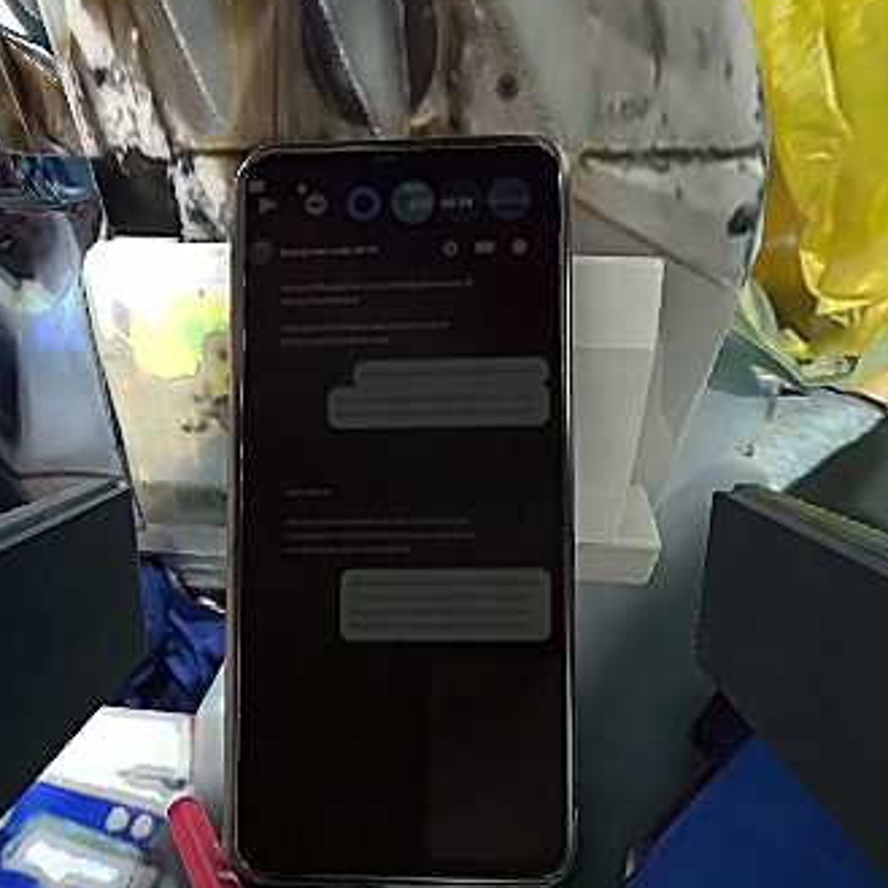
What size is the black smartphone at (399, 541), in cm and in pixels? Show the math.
Physical size ~ 16.2 cm
Edge pixels: (399, 138), (399, 884)
Apparent size = 884 - 138 = 746 px
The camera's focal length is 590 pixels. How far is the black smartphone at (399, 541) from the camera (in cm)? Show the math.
Depth = focal length * physical size / apparent size = 590 * 16.2 / 746 = 12.8 cm
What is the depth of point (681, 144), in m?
0.134
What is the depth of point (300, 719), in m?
0.128
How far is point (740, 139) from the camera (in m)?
0.132
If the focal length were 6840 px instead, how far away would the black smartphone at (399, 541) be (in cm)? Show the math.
Depth = focal length * physical size / apparent size = 6840 * 16.2 / 746 = 148.5 cm
